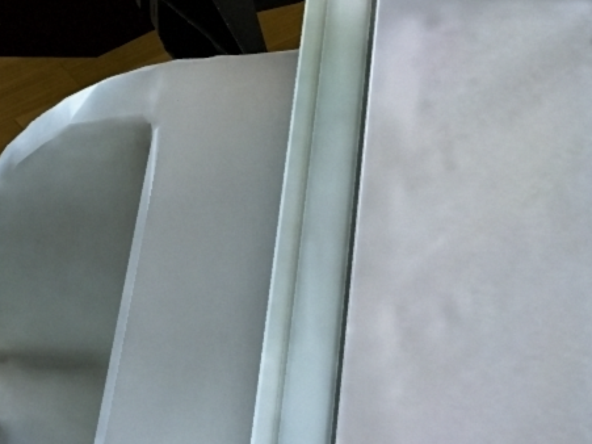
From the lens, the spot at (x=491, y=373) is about 58.1 cm away.
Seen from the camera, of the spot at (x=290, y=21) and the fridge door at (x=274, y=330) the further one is the spot at (x=290, y=21).
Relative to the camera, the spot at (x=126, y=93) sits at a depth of 70.8 cm.
